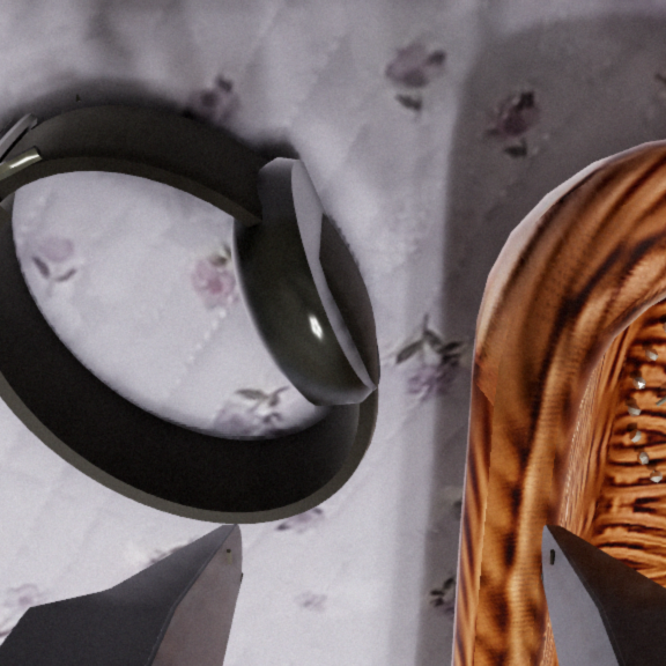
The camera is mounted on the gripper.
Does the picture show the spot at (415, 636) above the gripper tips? no
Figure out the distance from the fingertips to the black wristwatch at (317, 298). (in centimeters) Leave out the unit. 4.6
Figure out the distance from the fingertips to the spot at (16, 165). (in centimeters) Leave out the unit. 7.8
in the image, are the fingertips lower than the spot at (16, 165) yes
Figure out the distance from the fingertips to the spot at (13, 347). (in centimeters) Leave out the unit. 8.9
